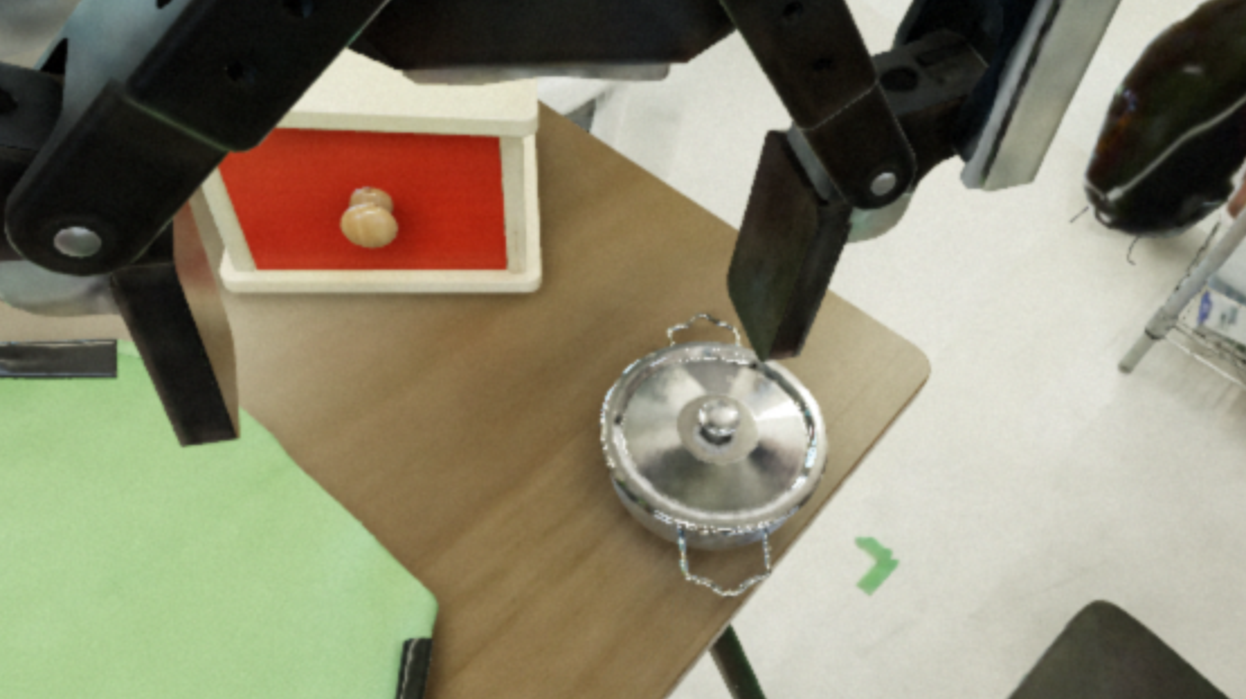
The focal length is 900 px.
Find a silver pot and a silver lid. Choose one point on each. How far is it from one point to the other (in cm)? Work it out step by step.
Silver pot: at (729, 542), depth ~ 37.9 cm
Silver lid: at (738, 473), depth ~ 37.8 cm
Gap in the image plane ~ 3.0 cm
Depth gap = 37.9 - 37.8 = 0.1 cm
Distance = sqrt(gap in the image plane**2 + depth gap**2) = sqrt(3.0**2 + 0.1**2) = 3.0 cm
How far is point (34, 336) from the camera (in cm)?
39.5
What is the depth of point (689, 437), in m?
0.384
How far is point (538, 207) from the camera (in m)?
0.499
